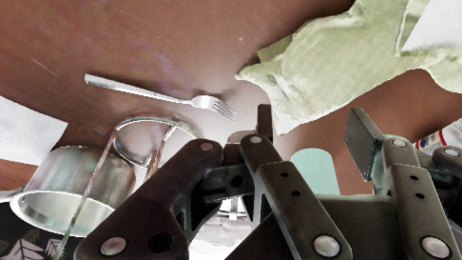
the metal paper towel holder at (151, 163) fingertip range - 0.360 m.
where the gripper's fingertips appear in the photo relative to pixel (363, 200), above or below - Above.
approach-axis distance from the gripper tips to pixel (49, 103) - 0.243 m.
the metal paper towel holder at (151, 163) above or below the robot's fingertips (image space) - Below.
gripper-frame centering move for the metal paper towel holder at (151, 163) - Left 0.182 m / down 0.187 m.
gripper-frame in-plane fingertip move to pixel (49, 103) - Left 0.296 m / down 0.088 m.
